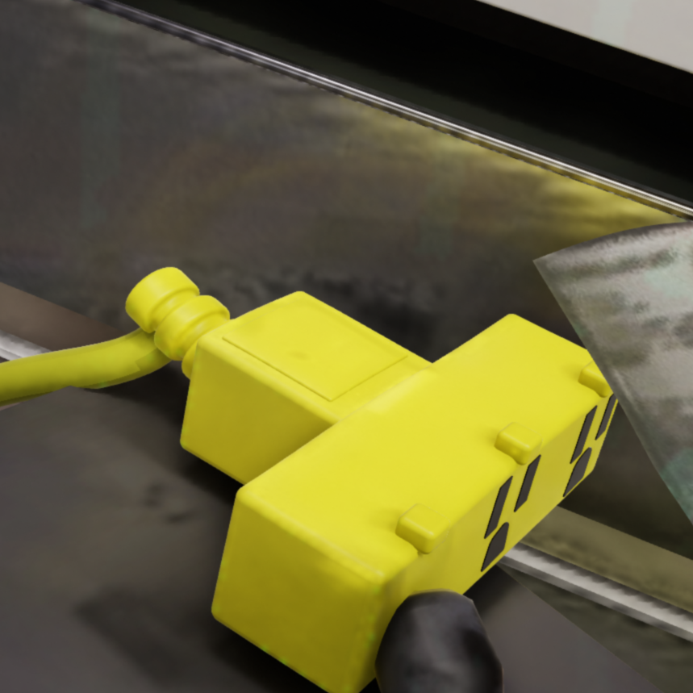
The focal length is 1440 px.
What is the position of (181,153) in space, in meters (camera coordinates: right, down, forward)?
(-0.043, -0.050, 0.370)

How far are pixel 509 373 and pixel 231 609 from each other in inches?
3.26

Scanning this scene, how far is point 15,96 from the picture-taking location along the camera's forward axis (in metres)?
0.380

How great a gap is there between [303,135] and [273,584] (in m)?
0.144

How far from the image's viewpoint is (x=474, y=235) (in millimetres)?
352

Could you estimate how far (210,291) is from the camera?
0.388 m

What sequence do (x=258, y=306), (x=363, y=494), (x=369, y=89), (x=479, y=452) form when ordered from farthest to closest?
(x=258, y=306) → (x=369, y=89) → (x=479, y=452) → (x=363, y=494)

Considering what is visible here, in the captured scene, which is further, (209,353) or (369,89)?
(369,89)

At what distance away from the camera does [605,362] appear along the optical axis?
0.196 m

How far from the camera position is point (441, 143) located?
343 mm

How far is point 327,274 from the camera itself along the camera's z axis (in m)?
0.372

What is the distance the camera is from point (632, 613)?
38.9 centimetres

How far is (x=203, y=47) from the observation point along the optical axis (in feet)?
1.159

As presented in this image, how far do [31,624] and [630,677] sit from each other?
0.115 metres

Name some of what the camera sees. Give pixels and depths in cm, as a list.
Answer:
- power strip [272, 396]: 28.0 cm

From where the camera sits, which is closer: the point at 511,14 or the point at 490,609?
the point at 490,609

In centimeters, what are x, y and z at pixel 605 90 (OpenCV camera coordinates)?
(6.8, -6.7, 37.3)
